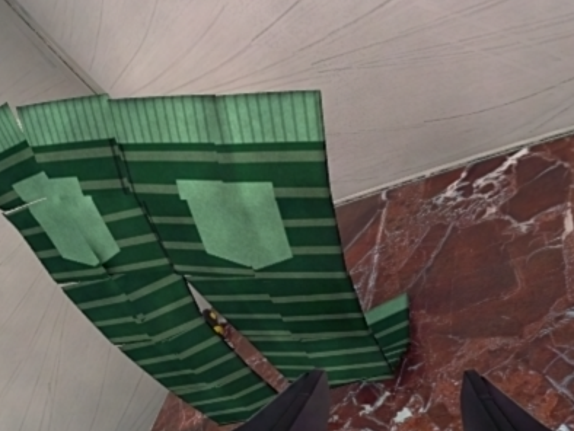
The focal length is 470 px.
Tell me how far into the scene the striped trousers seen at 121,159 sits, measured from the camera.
12.8 in
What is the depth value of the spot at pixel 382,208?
29.0 in
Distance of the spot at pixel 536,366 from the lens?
14.2 in
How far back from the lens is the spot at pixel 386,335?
20.8 in
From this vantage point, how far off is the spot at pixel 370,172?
32.3 in
